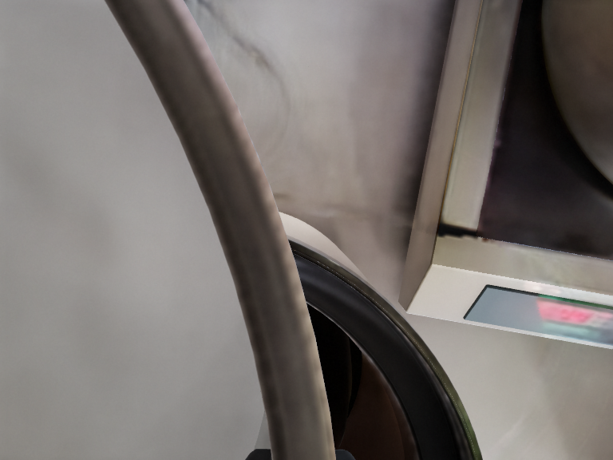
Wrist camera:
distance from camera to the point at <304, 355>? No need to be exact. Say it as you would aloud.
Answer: three inches
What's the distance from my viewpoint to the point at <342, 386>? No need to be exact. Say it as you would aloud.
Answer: sixteen inches
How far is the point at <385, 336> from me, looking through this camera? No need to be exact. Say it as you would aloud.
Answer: ten inches
